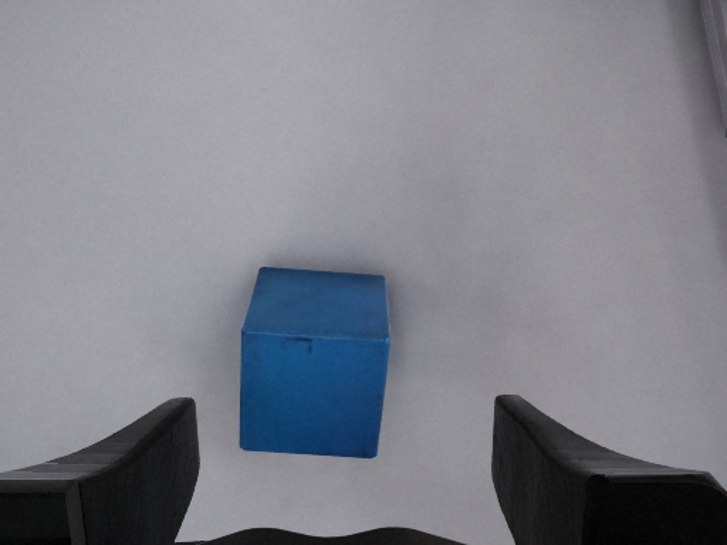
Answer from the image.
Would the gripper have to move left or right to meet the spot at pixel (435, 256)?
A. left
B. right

B. right

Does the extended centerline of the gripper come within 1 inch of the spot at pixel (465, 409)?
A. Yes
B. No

B. No

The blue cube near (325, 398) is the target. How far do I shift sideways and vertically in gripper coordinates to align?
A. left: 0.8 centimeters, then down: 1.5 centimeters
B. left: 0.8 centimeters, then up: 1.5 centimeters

A. left: 0.8 centimeters, then down: 1.5 centimeters

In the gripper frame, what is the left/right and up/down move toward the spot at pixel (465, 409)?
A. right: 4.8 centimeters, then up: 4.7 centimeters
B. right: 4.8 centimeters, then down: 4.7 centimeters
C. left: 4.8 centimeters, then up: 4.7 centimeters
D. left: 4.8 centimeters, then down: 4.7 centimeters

B. right: 4.8 centimeters, then down: 4.7 centimeters

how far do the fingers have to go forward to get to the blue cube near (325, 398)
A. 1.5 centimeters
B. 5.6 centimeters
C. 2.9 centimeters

B. 5.6 centimeters

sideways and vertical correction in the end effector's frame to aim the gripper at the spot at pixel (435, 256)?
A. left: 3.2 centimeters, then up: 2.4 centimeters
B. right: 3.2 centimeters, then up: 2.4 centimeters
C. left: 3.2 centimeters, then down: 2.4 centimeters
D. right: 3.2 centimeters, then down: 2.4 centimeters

B. right: 3.2 centimeters, then up: 2.4 centimeters

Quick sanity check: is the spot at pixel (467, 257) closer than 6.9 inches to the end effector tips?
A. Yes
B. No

A. Yes

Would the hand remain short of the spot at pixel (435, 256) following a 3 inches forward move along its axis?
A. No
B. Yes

B. Yes

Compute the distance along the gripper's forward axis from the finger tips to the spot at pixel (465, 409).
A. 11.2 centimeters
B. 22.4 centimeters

A. 11.2 centimeters

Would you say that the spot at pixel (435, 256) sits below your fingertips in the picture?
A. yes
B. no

B. no

